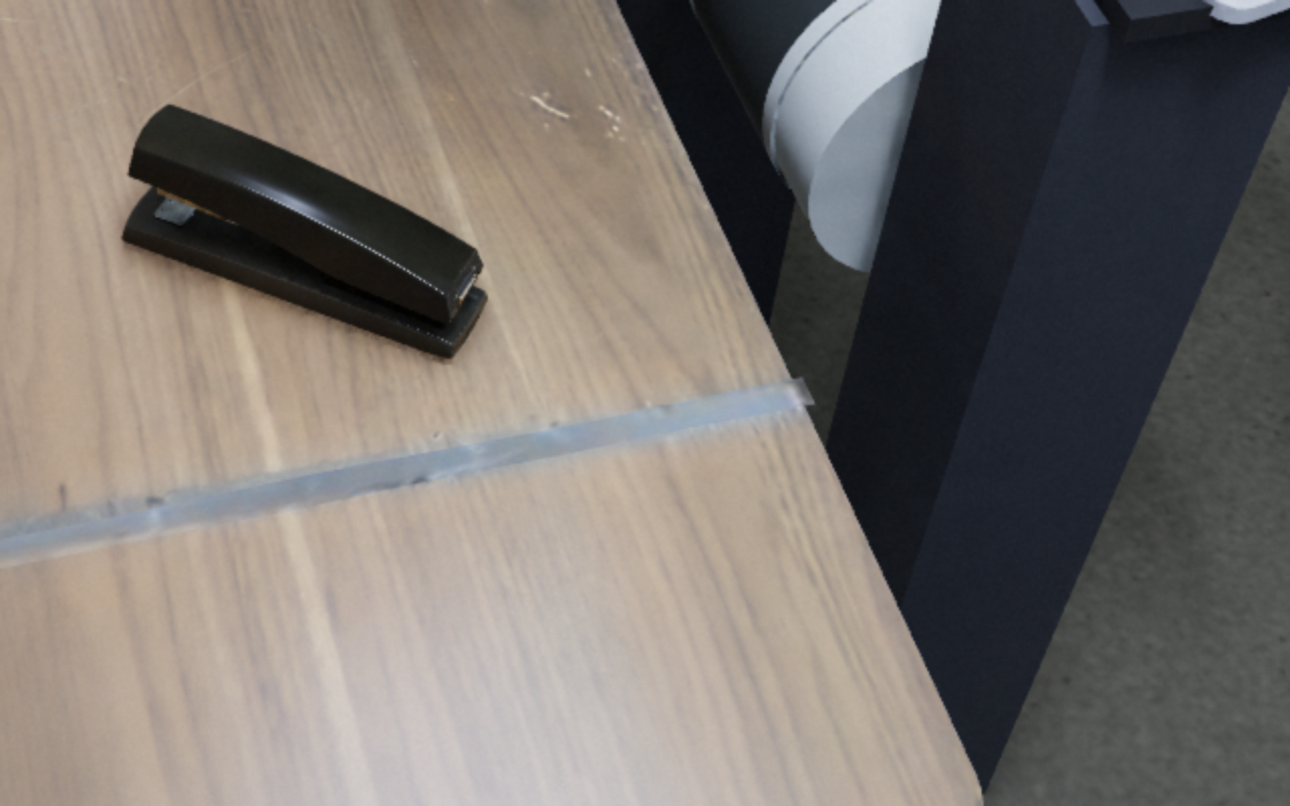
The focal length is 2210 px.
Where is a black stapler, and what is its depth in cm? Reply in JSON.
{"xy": [375, 262], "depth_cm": 89.9}
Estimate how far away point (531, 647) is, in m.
0.84
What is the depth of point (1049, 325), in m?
1.30
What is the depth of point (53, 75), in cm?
100.9
